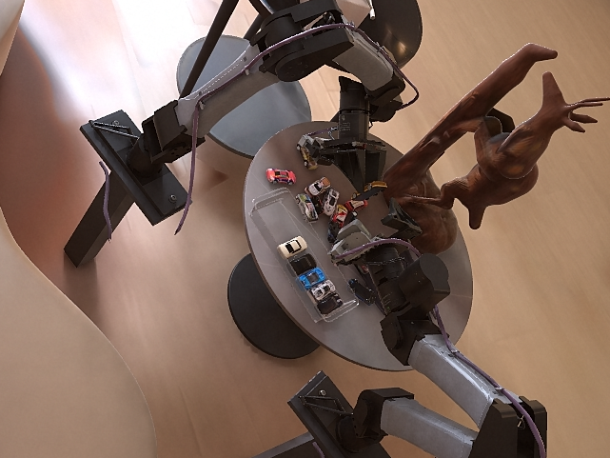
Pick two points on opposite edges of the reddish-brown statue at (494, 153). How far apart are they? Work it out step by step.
True size ~ 23.2 cm
Opposite edges: (450, 108), (529, 190)
Size in pixels = sqrt((529 - 450)**2 + (190 - 108)**2) = 114 px
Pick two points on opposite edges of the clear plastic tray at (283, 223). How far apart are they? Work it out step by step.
True size ~ 28.0 cm
Opposite edges: (264, 194), (339, 316)
Size in pixels = sqrt((339 - 264)**2 + (316 - 194)**2) = 143 px
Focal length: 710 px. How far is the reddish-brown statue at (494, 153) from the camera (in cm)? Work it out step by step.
Depth = focal length * true size / size in pixels = 710 * 23.2 / 114 = 144.5 cm
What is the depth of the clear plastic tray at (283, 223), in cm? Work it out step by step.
Depth = focal length * true size / size in pixels = 710 * 28.0 / 143 = 139.0 cm
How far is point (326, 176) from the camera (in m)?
1.562
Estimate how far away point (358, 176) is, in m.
1.292
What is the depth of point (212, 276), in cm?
176.5
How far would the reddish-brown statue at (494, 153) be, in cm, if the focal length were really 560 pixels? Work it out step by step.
Depth = focal length * true size / size in pixels = 560 * 23.2 / 114 = 114.0 cm
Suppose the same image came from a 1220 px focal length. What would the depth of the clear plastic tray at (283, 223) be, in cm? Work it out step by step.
Depth = focal length * true size / size in pixels = 1220 * 28.0 / 143 = 238.9 cm
